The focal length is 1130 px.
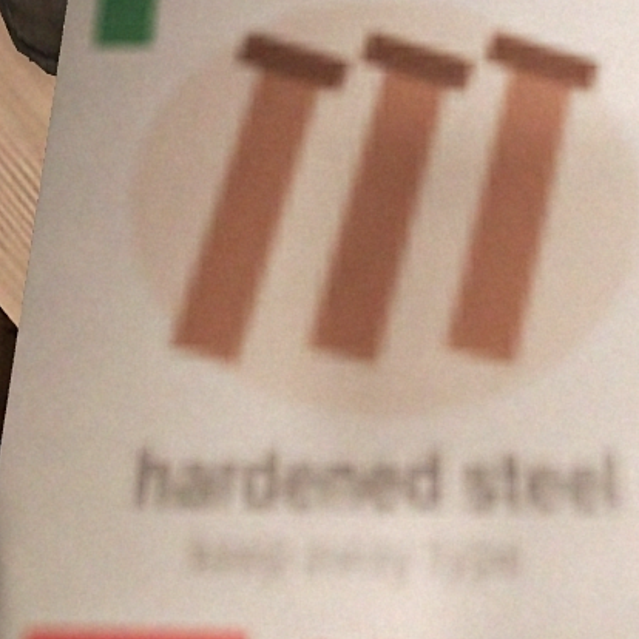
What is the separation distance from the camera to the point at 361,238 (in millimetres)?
108

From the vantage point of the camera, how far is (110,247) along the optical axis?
0.109 m

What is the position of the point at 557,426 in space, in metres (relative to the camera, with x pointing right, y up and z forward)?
(0.021, -0.009, 0.102)

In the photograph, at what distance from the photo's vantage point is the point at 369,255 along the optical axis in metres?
0.107

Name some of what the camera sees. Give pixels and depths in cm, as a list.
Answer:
- box (469, 437): 10.2 cm

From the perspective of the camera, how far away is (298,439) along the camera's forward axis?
10.3 centimetres

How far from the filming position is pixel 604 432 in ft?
0.332

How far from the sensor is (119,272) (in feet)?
0.355

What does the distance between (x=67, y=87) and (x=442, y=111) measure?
3.8 cm

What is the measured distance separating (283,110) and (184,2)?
1.7cm

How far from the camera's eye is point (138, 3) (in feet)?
0.384

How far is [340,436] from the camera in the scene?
0.102 meters

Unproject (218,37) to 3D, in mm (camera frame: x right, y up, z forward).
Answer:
(-11, 29, 115)

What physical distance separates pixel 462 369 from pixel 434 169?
20mm
